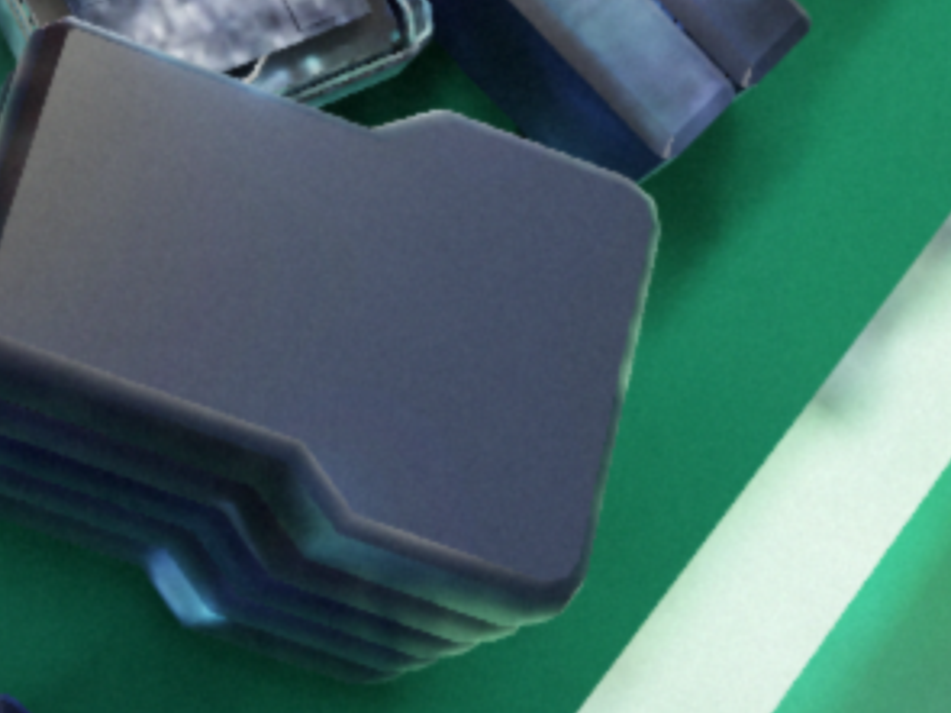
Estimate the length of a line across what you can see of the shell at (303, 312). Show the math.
True size ≈ 8.0 cm
Opposite edges: (247, 483), (366, 126)
Size in pixels = √((366 − 247)² + (483 − 126)²) = 376 px
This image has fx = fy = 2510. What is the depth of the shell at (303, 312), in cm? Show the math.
Depth = focal length × true size ÷ size in pixels = 2510 × 8.0 ÷ 376 = 53.4 cm
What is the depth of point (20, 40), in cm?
62.9
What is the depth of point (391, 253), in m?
0.52
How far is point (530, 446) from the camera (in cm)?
51.8
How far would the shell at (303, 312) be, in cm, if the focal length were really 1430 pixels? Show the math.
Depth = focal length × true size ÷ size in pixels = 1430 × 8.0 ÷ 376 = 30.4 cm
